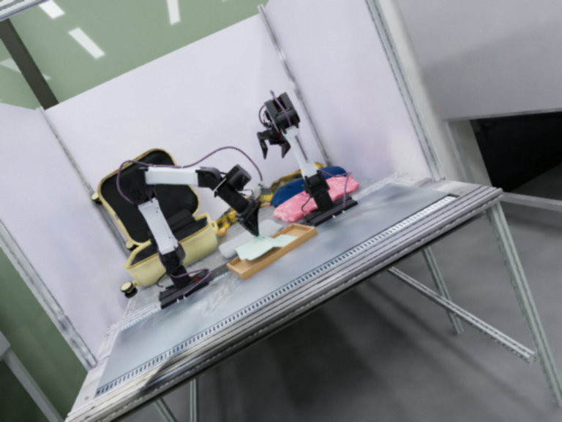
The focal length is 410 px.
From the camera's viewpoint, the closer of point [61, 78] and the light green folded cloth located at [256, 243] is the light green folded cloth located at [256, 243].
The depth gap between the wooden tray wall located at [312, 232] and the farther point [533, 45] is 27 cm.
The actual distance between the wooden tray wall located at [312, 232] and the light green folded cloth located at [256, 243] is close to 20 cm.
As for point [343, 415] and point [42, 384], the farther away is point [42, 384].
